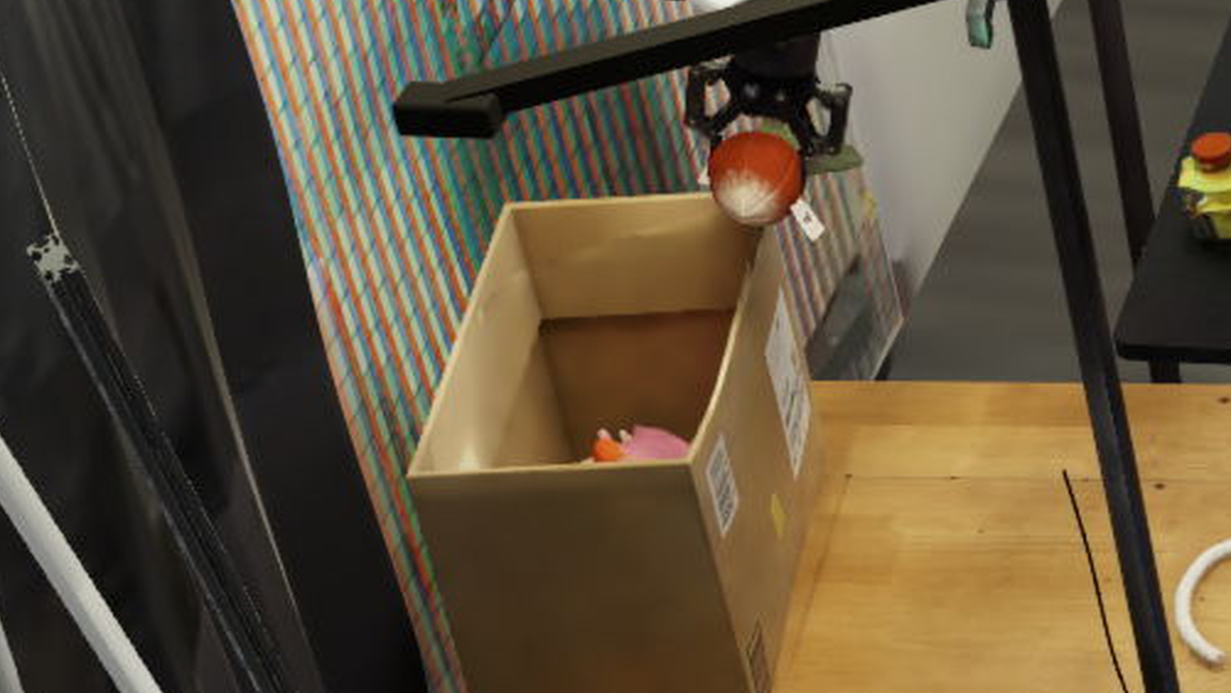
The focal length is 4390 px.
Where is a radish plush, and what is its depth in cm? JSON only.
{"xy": [748, 190], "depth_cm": 378.4}
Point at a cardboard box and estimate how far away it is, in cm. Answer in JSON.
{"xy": [595, 551], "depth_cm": 377.1}
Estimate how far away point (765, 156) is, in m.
3.79
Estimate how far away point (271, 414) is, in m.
3.88
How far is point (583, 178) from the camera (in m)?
4.75
